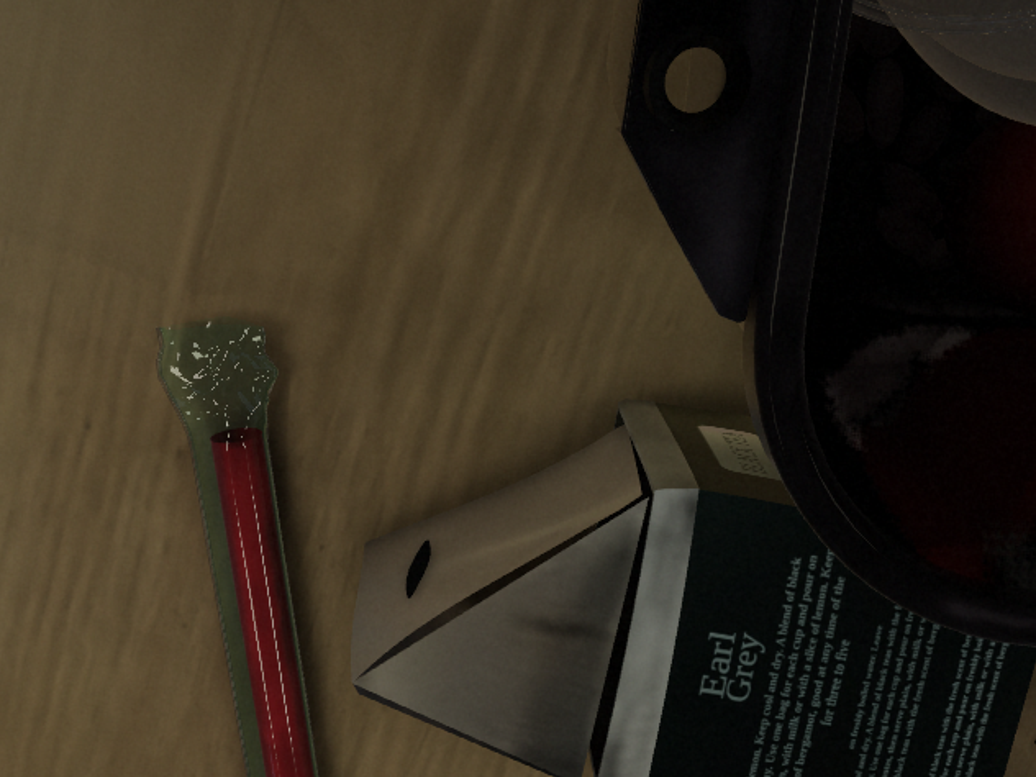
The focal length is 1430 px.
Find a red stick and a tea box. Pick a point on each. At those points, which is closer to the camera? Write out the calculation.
Red stick: at (243, 528), depth ≈ 32.5 cm
Tea box: at (720, 712), depth ≈ 28.4 cm
Comparison: 28.4 < 32.5
Answer: tea box
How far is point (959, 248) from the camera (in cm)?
28.4
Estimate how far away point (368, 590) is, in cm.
31.4
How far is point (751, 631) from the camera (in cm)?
27.8
